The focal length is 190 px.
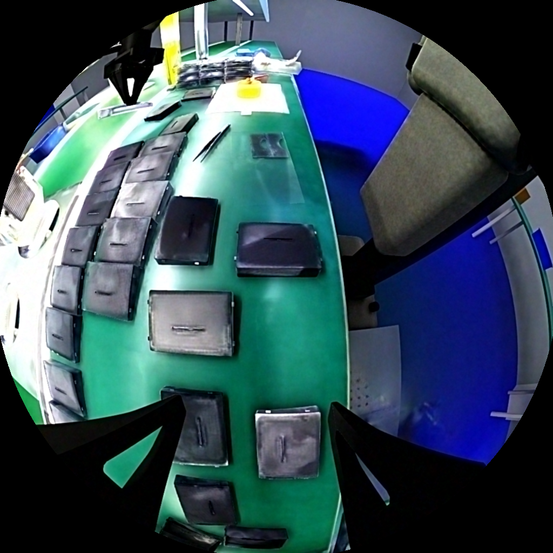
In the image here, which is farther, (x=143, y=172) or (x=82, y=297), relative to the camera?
(x=143, y=172)

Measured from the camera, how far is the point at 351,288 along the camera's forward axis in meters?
0.68

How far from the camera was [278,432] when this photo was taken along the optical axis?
129mm

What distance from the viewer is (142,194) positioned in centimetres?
18.4

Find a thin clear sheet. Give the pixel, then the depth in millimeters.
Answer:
(257, 156), 235 millimeters

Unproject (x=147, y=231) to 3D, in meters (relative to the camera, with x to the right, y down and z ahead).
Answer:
(-0.135, -0.047, 0.170)

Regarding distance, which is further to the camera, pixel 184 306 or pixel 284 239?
pixel 284 239

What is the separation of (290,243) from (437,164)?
228mm

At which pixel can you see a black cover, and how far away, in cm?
(184, 122), 24.1 cm

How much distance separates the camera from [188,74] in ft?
0.99

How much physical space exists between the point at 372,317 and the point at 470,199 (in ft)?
2.21

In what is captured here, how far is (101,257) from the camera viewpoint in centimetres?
15.9

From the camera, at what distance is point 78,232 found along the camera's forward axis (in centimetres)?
15.6

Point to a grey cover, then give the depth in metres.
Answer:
[183,314], 0.151 metres

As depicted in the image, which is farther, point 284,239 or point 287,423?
point 284,239

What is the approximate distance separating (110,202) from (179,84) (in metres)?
0.50

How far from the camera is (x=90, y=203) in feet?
0.57

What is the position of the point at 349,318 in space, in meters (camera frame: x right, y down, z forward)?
(0.294, 0.168, 0.733)

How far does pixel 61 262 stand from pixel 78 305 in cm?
8.5

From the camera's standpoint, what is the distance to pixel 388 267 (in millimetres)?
495

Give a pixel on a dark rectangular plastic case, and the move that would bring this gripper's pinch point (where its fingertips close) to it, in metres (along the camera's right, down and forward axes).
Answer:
(219,486), offset (-0.043, 0.134, 0.022)
